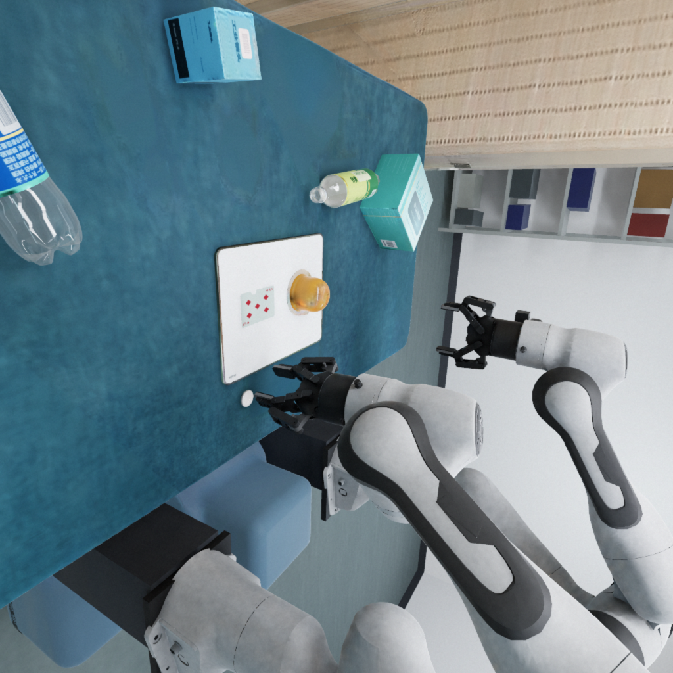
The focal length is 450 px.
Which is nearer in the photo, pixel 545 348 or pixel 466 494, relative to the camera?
pixel 466 494

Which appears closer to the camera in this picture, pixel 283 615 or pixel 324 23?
pixel 283 615

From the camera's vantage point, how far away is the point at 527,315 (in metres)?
0.910

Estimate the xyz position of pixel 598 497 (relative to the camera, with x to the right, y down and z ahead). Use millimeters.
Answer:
(408, 251, 707)

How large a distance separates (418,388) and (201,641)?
0.483m

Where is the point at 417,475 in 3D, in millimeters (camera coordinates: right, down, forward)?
(79, 137, 448)

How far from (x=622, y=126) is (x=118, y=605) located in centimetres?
146.8

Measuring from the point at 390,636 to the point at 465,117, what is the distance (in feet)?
4.124

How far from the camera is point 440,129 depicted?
1314 millimetres

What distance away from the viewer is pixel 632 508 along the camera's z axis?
0.690 metres

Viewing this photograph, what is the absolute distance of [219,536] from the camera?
794mm

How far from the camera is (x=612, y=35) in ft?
3.635

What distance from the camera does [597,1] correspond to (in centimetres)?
112.0

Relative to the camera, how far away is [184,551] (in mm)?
745

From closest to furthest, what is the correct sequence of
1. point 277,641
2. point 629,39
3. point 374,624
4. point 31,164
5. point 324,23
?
point 31,164 → point 374,624 → point 277,641 → point 629,39 → point 324,23

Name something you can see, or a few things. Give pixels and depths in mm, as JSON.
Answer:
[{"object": "white board", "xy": [231, 277], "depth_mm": 700}, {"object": "clear bottle", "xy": [326, 193], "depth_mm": 819}, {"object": "teal box", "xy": [403, 225], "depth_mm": 1024}, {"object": "playing card", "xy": [252, 305], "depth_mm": 754}, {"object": "orange jelly cup", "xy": [307, 294], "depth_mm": 823}, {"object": "small blue box", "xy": [196, 51], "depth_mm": 525}]

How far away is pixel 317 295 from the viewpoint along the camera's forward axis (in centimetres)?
82.5

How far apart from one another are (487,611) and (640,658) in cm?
52.8
